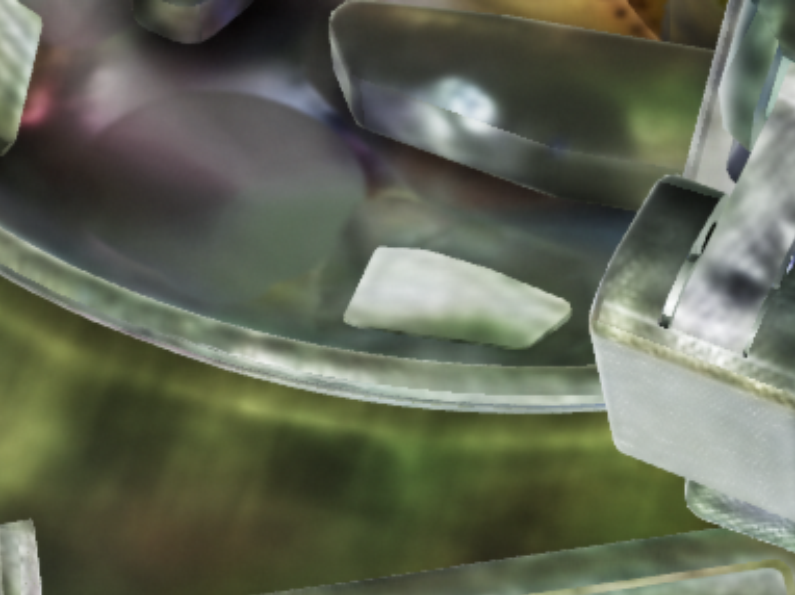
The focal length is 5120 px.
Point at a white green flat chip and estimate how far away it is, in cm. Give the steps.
Pixel: (425, 281)
Endpoints: (360, 283), (567, 318)
Apparent size = √((567 − 360)² + (318 − 283)²) = 210 px
Physical size ≈ 3.6 cm
Depth = focal length × physical size / apparent size = 5120 × 3.6 / 210 = 87.8 cm
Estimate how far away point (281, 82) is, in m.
0.894
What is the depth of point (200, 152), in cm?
87.9
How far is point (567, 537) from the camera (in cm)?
83.7
